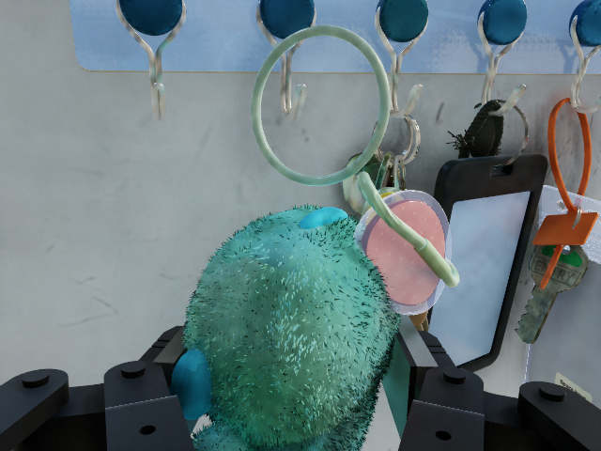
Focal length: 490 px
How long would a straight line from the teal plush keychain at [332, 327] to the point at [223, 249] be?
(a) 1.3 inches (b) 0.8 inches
a
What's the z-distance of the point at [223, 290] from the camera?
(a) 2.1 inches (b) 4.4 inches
b
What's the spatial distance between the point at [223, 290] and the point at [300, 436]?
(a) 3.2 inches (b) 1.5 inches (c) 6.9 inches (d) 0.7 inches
b
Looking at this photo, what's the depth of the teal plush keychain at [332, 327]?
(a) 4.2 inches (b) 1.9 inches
a
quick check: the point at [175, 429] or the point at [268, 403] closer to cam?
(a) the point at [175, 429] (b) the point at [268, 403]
a
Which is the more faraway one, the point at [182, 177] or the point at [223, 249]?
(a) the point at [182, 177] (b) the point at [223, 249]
a
